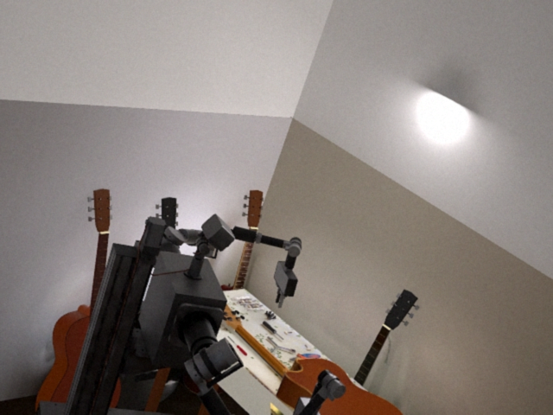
The spot at [108, 264] appears at a camera distance of 3.27m.
In the depth comparison of the spot at [152, 319] and the acoustic guitar at [254, 218], the closer one is the spot at [152, 319].
In this image, the depth of the black guitar at [406, 305] is roughly 4.13m.
Measured in 3D, the distance from the black guitar at [406, 305] to the acoustic guitar at [254, 218] is 0.91m.
The spot at [112, 296] appears at a camera distance of 3.25m.
The distance from the camera to the spot at [295, 238] comes out to 4.10m.
